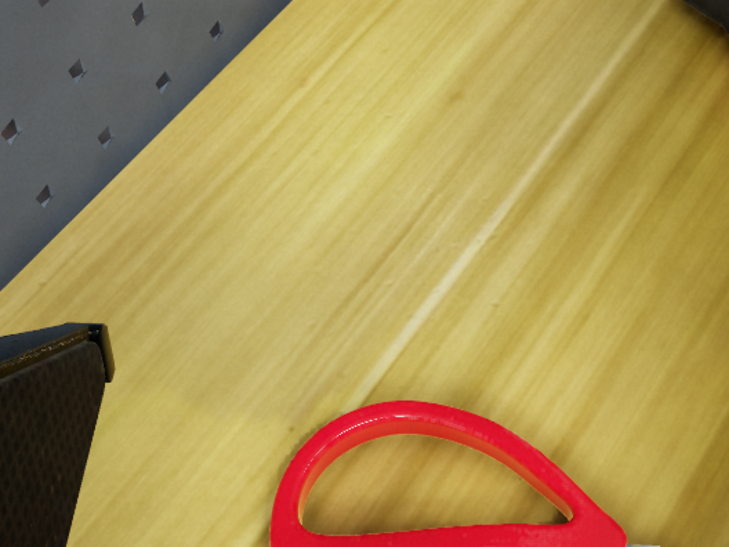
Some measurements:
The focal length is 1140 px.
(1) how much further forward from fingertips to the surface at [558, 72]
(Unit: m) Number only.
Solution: 0.242
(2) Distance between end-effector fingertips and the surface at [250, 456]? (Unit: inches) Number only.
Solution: 7.1
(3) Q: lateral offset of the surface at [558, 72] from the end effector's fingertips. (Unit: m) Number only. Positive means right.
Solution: 0.012
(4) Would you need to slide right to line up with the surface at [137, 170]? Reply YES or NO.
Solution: NO.
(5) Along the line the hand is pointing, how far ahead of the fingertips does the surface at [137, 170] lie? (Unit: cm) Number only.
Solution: 20.5
